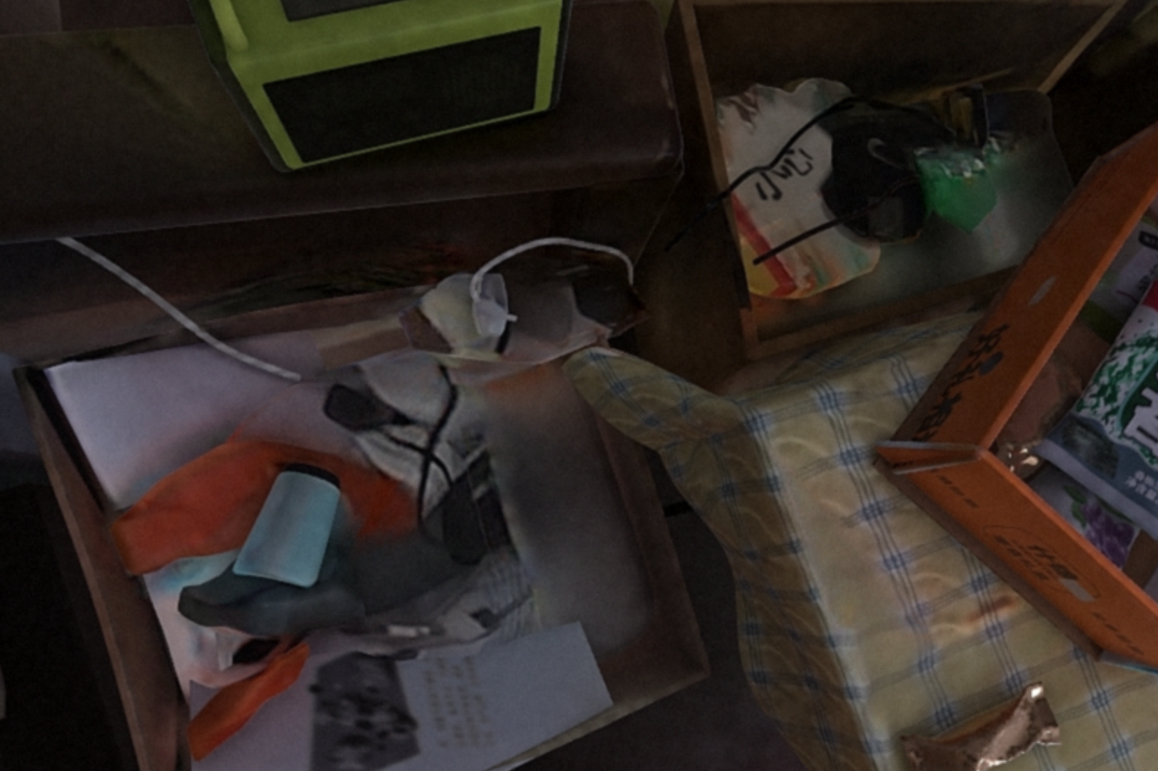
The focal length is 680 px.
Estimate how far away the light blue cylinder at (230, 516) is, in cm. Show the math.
Real size ≈ 12.8 cm
Endpoints: (222, 444), (244, 632)
Size in the image = √((244 - 222)² + (632 - 444)²) = 189 px
Depth = focal length × real size / size in the image = 680 × 12.8 / 189 = 46.1 cm
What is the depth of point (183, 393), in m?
0.463
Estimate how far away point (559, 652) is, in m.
0.501
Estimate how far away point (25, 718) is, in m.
0.476
